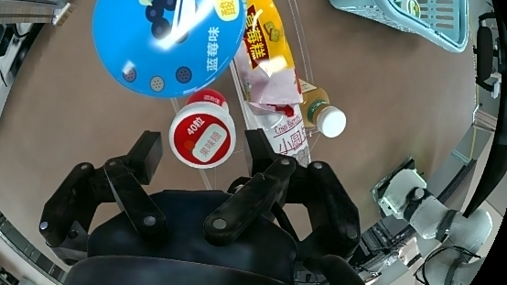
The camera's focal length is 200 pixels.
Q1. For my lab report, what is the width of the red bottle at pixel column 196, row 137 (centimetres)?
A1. 5.3 centimetres

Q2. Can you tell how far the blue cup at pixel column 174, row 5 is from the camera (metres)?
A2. 0.098 metres

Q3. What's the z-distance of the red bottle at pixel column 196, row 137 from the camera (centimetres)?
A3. 16.0 centimetres

